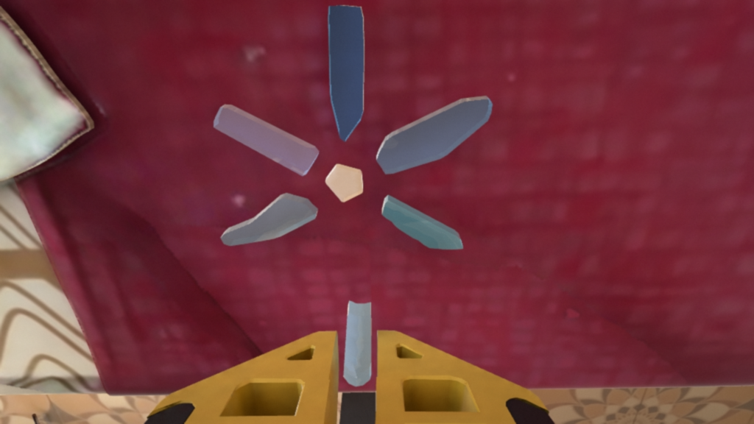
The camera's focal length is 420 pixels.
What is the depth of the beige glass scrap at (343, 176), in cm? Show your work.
Actual size ≈ 1.0 cm
Endpoints: (334, 166), (359, 195)
Size in the image = √((359 - 334)² + (195 - 166)²) = 38 px
Depth = focal length · actual size / size in the image = 420 · 1.0 / 38 = 11.1 cm
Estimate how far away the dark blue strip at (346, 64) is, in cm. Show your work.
Actual size ≈ 3.0 cm
Endpoints: (345, 6), (348, 136)
Size in the image = √((348 - 345)² + (136 - 6)²) = 130 px
Depth = focal length · actual size / size in the image = 420 · 3.0 / 130 = 9.7 cm
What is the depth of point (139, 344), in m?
0.146
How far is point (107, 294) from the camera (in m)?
0.136
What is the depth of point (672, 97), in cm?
10.7
